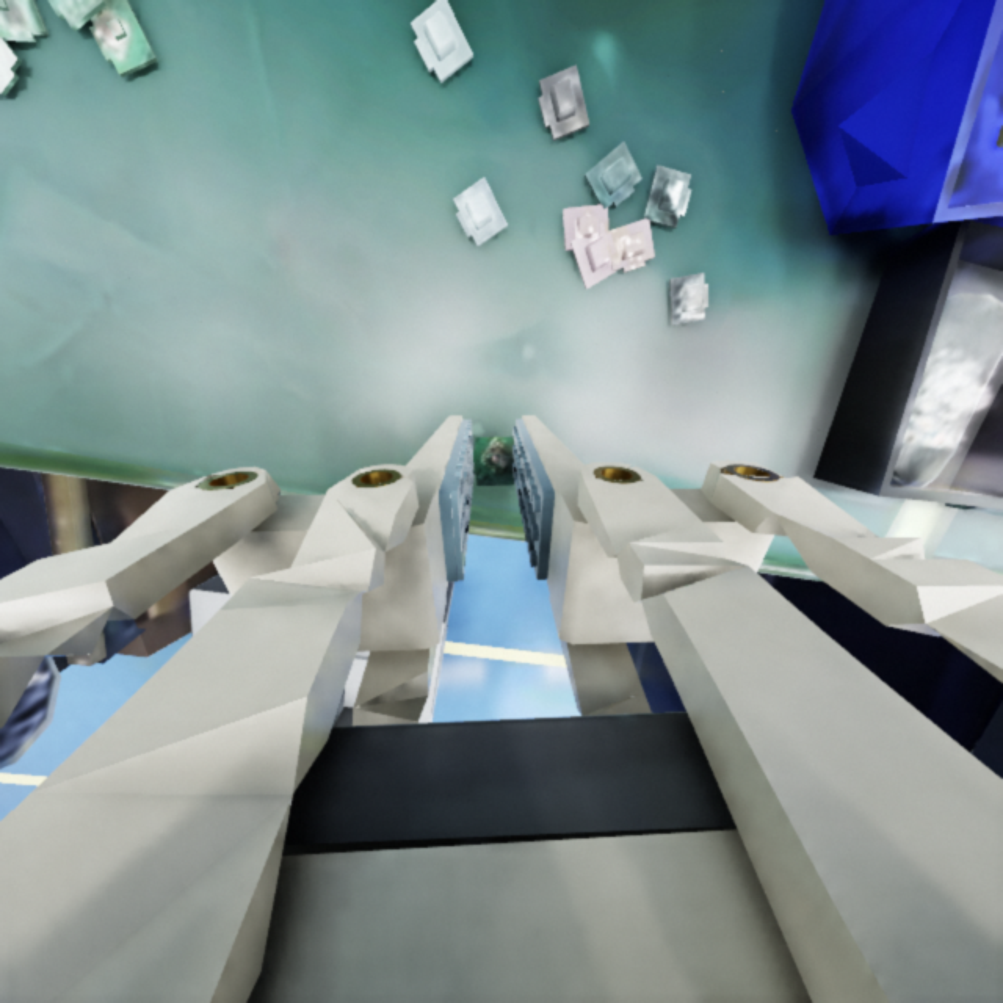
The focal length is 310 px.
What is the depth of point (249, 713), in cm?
1.5
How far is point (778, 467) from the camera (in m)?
0.142
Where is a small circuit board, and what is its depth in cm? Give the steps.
Pixel: (107, 24)
Edges: (99, 46), (140, 26)
Span in the image = sqrt((140 - 99)^2 + (46 - 26)^2) = 46 px
True span: about 1.5 cm
Depth = focal length * true span / span in the image = 310 * 1.5 / 46 = 10.1 cm
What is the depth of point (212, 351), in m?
0.121
